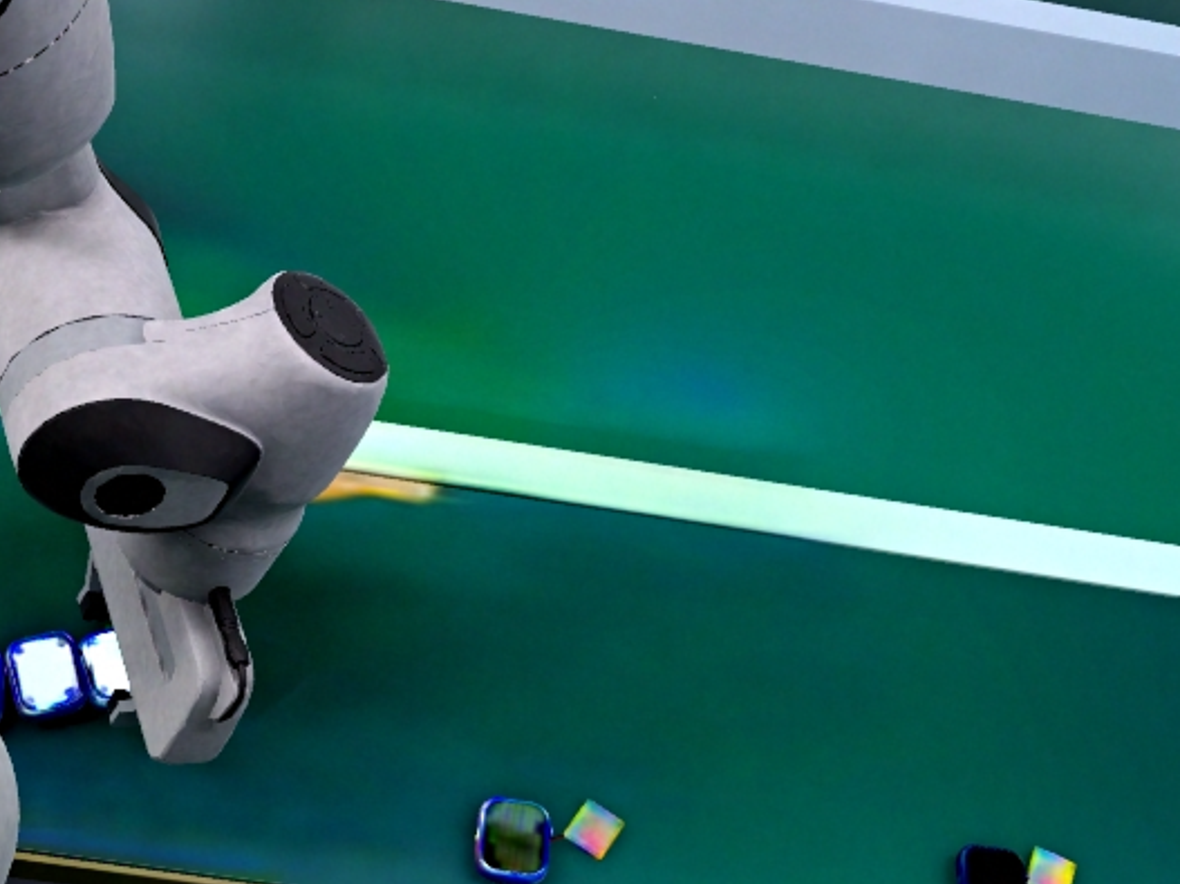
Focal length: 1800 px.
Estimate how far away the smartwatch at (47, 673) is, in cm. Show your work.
Actual size ≈ 5.0 cm
Edge pixels: (38, 635), (58, 715)
Size in pixels = √((58 − 38)² + (715 − 635)²) = 82 px
Depth = focal length × actual size / size in pixels = 1800 × 5.0 / 82 = 109.8 cm
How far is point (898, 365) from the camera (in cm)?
131.7
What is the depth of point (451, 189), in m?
1.353
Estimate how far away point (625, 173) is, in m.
1.394
